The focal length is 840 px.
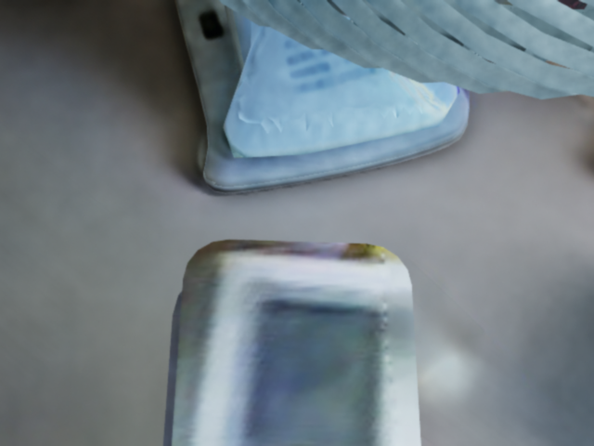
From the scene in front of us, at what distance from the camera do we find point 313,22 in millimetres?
160

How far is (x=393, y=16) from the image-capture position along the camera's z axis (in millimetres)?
139

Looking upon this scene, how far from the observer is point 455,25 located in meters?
0.135

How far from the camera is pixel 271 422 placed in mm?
176

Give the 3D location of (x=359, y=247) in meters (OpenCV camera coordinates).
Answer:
(0.015, 0.006, 0.195)

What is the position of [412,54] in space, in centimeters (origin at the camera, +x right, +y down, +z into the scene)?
(2.1, -3.1, 15.2)

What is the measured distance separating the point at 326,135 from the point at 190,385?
12.4 cm

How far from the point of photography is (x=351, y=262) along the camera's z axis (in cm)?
19.3

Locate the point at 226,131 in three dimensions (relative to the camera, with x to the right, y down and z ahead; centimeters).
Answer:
(-2.4, -3.1, 28.3)

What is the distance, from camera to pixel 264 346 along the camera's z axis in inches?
7.21

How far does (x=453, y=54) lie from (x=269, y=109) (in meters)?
0.133

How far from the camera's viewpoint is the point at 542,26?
0.172 metres

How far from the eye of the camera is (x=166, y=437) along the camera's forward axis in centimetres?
19.8

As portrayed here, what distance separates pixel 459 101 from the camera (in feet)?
1.031

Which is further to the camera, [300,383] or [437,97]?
[437,97]

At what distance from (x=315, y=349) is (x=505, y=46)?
78mm

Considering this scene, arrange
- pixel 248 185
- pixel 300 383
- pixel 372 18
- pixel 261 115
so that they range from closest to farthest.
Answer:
pixel 372 18
pixel 300 383
pixel 261 115
pixel 248 185

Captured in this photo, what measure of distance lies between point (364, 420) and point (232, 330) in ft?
0.112

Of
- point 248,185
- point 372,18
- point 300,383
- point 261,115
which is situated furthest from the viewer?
point 248,185

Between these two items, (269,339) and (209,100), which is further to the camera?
(209,100)

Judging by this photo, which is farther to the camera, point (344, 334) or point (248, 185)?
point (248, 185)

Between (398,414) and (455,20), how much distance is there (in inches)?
3.35

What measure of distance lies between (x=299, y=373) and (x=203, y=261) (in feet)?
0.110
